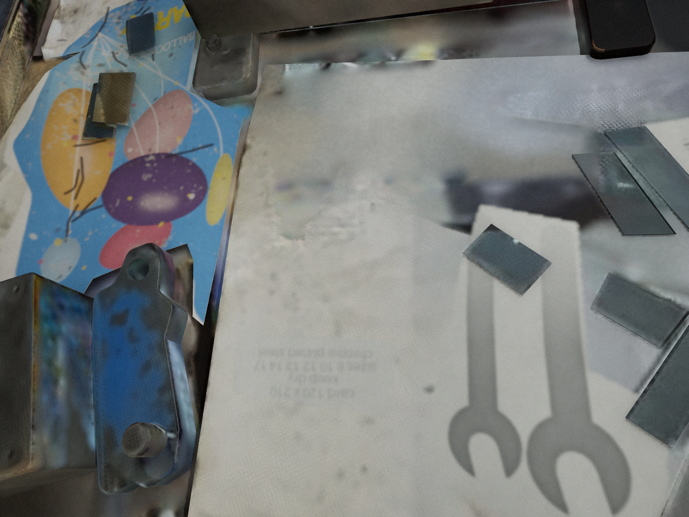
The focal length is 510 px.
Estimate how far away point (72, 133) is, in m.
0.371
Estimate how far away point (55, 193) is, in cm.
35.6
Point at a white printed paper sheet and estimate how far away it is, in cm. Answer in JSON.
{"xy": [330, 229], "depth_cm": 29.9}
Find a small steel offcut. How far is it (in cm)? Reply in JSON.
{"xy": [103, 131], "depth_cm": 36.9}
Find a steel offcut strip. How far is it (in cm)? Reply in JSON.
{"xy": [637, 308], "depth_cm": 24.8}
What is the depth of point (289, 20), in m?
0.350
